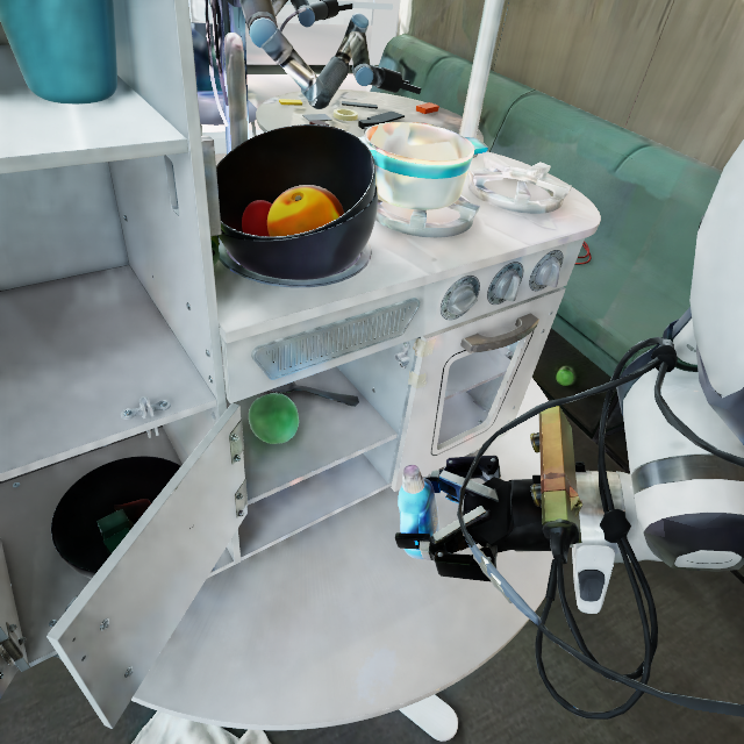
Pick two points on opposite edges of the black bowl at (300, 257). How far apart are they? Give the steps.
Physical size ≈ 13.7 cm
Edges: (239, 263), (374, 224)
Size in the image = sqrt((374 - 239)^2 + (263 - 224)^2) = 141 px
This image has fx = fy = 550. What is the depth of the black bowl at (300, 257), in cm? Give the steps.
Distance = focal length * physical size / size in the image = 550 * 13.7 / 141 = 53.4 cm
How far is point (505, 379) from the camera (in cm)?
83.6
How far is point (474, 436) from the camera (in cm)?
88.3
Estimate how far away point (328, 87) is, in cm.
184.7
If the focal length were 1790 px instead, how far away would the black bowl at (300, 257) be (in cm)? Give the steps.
Distance = focal length * physical size / size in the image = 1790 * 13.7 / 141 = 173.9 cm
